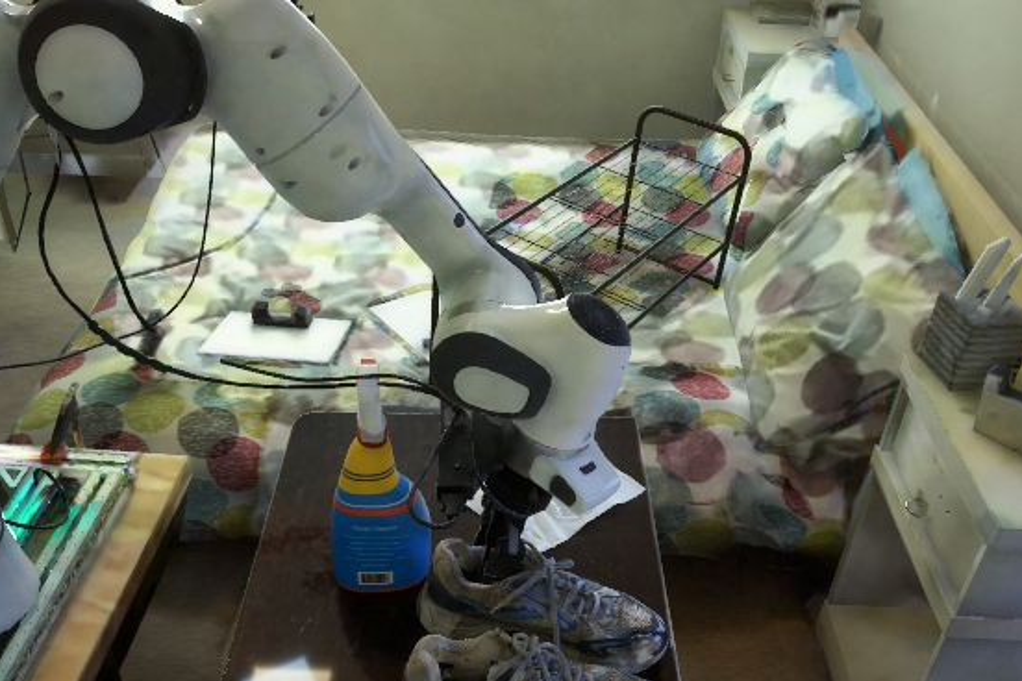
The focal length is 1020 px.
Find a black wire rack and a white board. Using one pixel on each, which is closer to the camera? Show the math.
Black wire rack: pixel (552, 280), depth ≈ 178.5 cm
White board: pixel (282, 343), depth ≈ 225.4 cm
Compare the depths: 178.5 < 225.4
Closer: black wire rack
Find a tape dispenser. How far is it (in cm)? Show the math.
Position in the image: (280, 306)
Edge pixels: (251, 309), (312, 314)
Span in the image = √((312 - 251)² + (314 - 309)²) = 61 px
Real span ≈ 13.7 cm
Distance from the camera = focal length × real span / span in the image = 1020 × 13.7 / 61 = 229.1 cm
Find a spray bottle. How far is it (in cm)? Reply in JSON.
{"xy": [374, 506], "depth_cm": 109.5}
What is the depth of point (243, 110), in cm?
76.1
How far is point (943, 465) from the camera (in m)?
1.663
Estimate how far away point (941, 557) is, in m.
1.655
